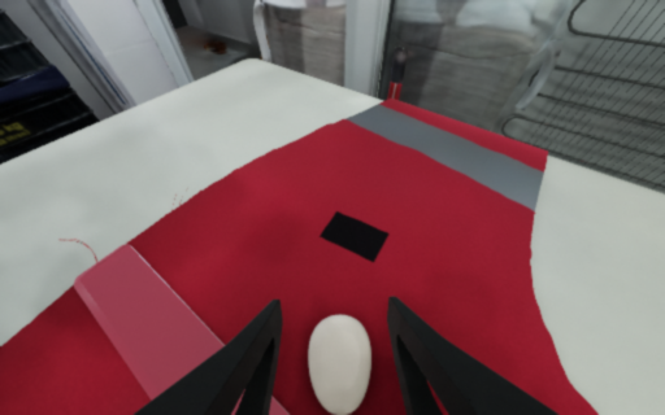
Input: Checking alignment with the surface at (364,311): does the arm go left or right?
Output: Right.
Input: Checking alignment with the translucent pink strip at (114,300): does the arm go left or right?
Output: Left.
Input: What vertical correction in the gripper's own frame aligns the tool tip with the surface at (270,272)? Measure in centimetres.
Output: Down 1.3 centimetres.
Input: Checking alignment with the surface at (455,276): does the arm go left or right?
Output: Right.
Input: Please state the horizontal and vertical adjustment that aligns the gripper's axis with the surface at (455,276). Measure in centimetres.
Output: Right 7.5 centimetres, then down 1.3 centimetres.
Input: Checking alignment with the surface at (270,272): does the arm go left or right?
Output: Left.
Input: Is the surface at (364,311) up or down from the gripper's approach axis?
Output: Down.
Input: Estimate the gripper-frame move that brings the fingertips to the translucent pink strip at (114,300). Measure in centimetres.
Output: Left 12.7 centimetres, then down 2.0 centimetres, then forward 2.8 centimetres.
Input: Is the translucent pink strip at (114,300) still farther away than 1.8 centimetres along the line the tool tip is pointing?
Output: Yes.
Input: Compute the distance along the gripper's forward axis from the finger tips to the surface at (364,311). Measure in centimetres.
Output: About 2.1 centimetres.
